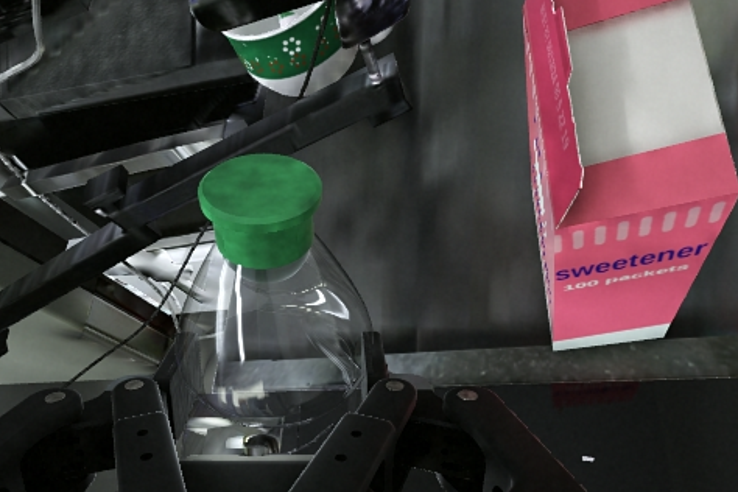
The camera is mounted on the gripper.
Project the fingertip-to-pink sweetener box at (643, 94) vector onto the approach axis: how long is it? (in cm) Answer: 5.8
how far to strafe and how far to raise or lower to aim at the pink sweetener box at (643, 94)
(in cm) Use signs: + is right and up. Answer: (14.4, 8.7)
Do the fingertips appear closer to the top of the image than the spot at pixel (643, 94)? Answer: no
